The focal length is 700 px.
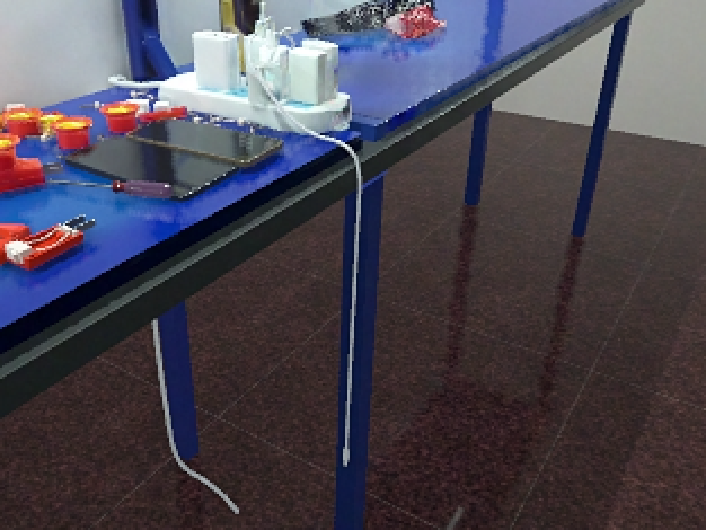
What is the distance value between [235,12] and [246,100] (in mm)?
241

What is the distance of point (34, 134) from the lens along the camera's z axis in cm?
74.1

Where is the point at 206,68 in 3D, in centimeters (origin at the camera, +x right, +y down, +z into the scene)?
(-18.3, -24.3, 82.9)

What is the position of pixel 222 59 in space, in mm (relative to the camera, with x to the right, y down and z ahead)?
(-160, -248, 812)

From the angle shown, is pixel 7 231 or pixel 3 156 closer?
pixel 7 231

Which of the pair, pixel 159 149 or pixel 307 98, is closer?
pixel 159 149

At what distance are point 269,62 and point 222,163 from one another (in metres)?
0.18

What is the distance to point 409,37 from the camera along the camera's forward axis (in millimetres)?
1223

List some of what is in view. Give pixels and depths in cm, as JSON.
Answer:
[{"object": "white electrical accessory", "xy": [305, 95], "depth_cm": 78.5}, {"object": "black phone", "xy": [104, 159], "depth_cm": 67.3}, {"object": "red lamp socket", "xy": [7, 170], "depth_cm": 60.6}]

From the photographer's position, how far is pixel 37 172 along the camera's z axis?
2.036 feet

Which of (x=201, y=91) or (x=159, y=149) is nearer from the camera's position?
(x=159, y=149)

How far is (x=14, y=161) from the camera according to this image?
611mm

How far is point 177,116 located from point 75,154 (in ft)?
0.48

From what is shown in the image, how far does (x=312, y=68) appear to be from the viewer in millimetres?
766

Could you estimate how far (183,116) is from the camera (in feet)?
2.62

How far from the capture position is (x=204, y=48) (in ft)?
2.68

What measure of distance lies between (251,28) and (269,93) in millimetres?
287

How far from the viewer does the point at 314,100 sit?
78.1 centimetres
